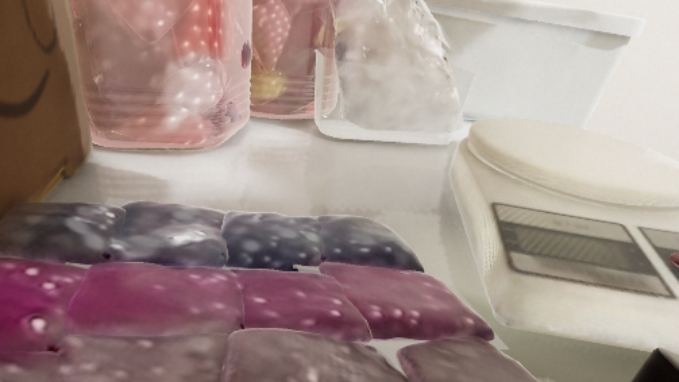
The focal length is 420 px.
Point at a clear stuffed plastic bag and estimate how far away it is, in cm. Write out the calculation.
Pixel: (379, 54)
Edge pixels: (334, 40), (476, 75)
Size in pixels = √((476 − 334)² + (75 − 40)²) = 146 px
Actual size ≈ 12.7 cm
Depth = focal length × actual size ÷ size in pixels = 420 × 12.7 ÷ 146 = 36.5 cm
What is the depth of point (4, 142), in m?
0.16
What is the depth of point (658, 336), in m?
0.16
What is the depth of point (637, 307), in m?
0.16
